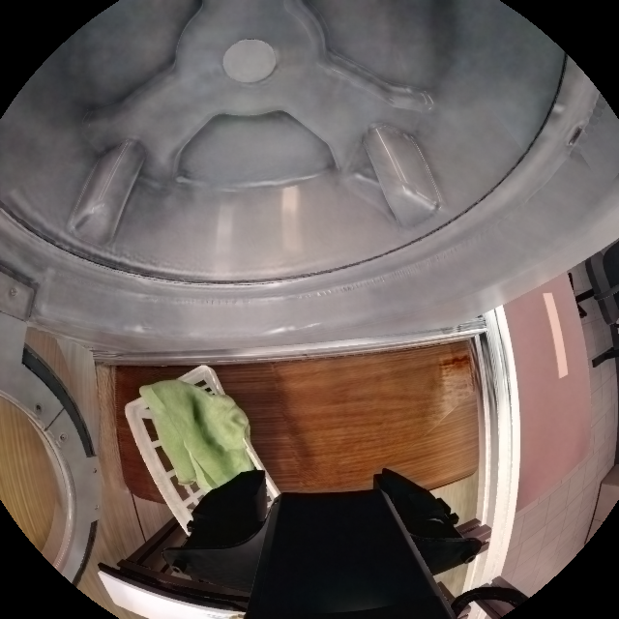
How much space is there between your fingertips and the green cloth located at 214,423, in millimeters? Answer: 95
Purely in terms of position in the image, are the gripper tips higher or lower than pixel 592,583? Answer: Higher.
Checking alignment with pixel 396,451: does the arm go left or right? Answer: right
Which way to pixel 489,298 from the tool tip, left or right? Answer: right
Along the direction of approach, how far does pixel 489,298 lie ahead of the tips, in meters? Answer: 0.014
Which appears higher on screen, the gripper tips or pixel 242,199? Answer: Pixel 242,199.
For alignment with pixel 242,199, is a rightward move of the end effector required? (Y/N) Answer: N.
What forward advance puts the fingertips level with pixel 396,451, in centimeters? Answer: 12.6
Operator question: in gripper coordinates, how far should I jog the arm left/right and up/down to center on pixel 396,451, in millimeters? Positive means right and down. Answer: 87, 44
